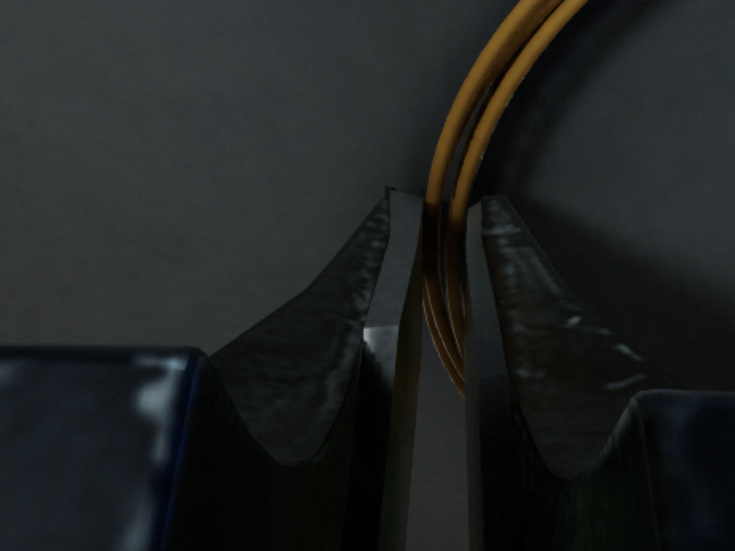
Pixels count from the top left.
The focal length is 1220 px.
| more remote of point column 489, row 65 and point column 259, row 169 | Point column 259, row 169 |
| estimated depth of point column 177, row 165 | 15.9 cm |
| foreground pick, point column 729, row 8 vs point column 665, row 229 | Point column 729, row 8 |
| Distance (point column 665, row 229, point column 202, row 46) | 6.2 cm |
